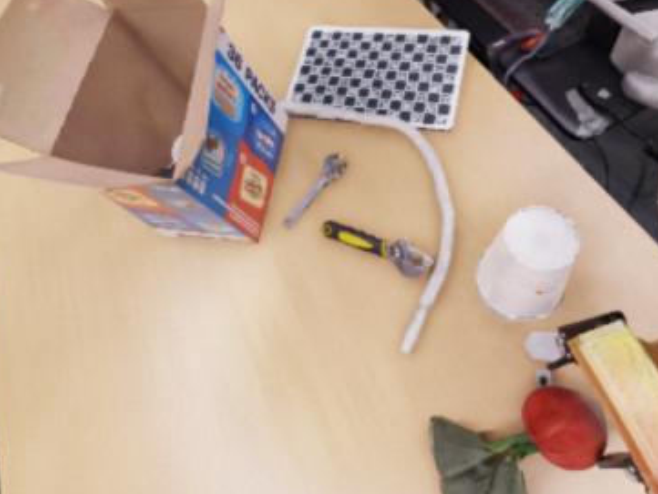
Could you tell me the width of the white cup @ (540, 243) in meters? Answer in JSON.
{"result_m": 0.081}

How much distance separates the camera from the white flexible tube in meters? Answer in JSON.
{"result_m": 0.612}

What's the range from the camera to the cardboard snack box @ (42, 70) in meters? Answer in JSON.
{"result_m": 0.475}

Please determine how far apart the white flexible tube @ (432, 161) and the cardboard snack box @ (42, 70) are. I need it in meters. Answer in JSON.
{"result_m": 0.507}

what is distance of the white cup @ (540, 243) to the camera
I need it in meters. Answer in JSON.
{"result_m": 0.347}

